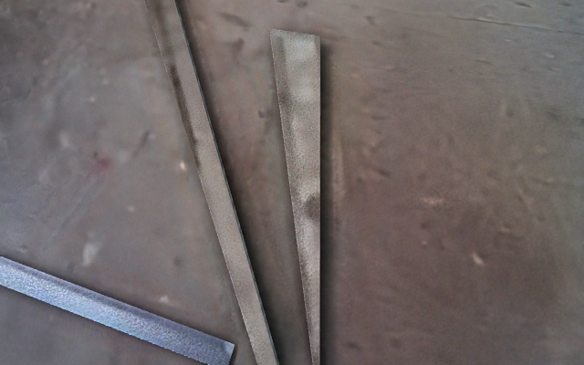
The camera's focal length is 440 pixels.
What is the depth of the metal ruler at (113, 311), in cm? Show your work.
True size ≈ 3.0 cm
Edge pixels: (108, 325), (118, 300)
Apparent size = √((118 − 108)² + (325 − 300)²) = 27 px
Depth = focal length × true size ÷ apparent size = 440 × 3.0 ÷ 27 = 48.9 cm
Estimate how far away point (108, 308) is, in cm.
51.4
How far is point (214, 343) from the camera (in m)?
0.499
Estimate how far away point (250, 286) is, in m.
0.495
